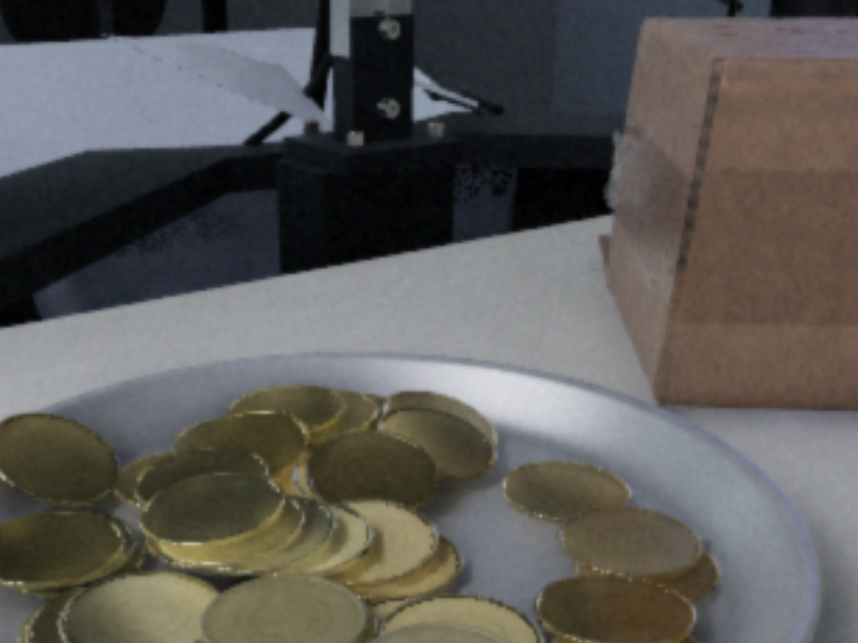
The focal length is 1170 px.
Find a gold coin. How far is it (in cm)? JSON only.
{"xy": [641, 610], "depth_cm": 24.4}
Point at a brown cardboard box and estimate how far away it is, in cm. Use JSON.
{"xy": [753, 143], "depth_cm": 32.5}
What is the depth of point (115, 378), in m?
0.382
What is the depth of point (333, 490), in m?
0.290
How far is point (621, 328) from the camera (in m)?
0.433
